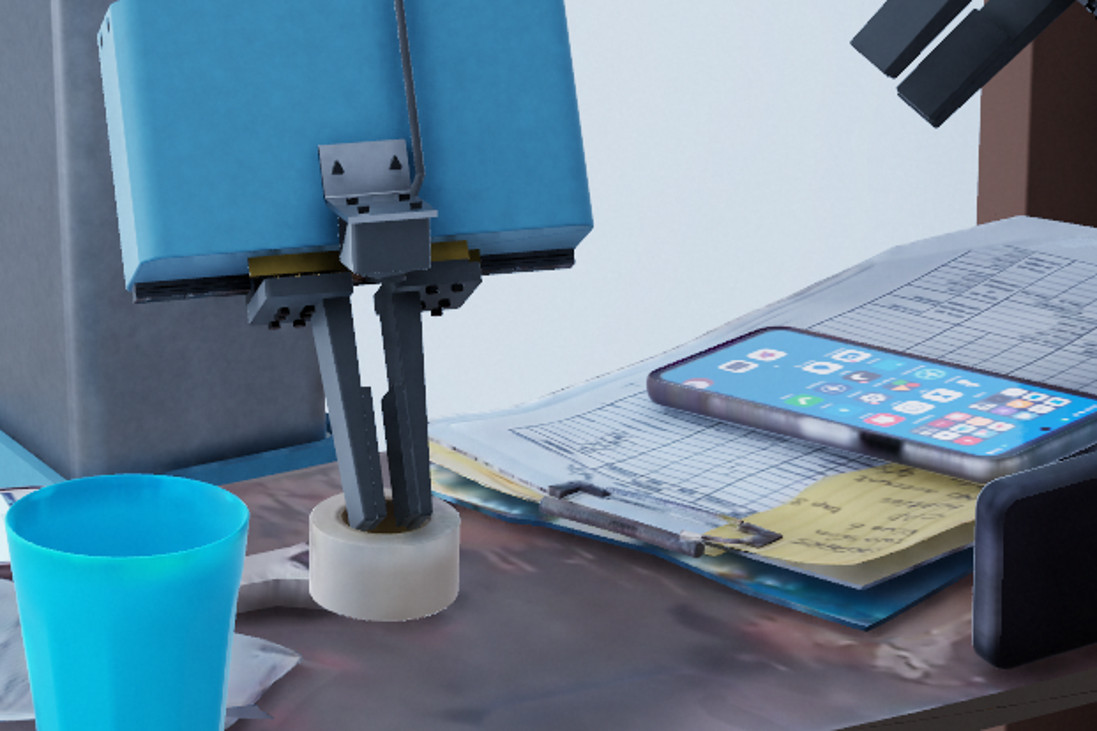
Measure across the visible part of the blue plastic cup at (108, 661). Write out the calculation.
Real size ~ 6.1 cm
Opposite edges: (26, 661), (230, 661)
Size in the image = 230 - 26 = 204 px
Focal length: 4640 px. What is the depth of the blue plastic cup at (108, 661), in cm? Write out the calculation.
Distance from the camera = focal length * real size / size in the image = 4640 * 6.1 / 204 = 138.7 cm
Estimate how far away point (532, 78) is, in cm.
142.8
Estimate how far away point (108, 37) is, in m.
1.433
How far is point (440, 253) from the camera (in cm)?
142.0
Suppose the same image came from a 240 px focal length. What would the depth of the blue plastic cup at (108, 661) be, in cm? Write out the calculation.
Distance from the camera = focal length * real size / size in the image = 240 * 6.1 / 204 = 7.2 cm
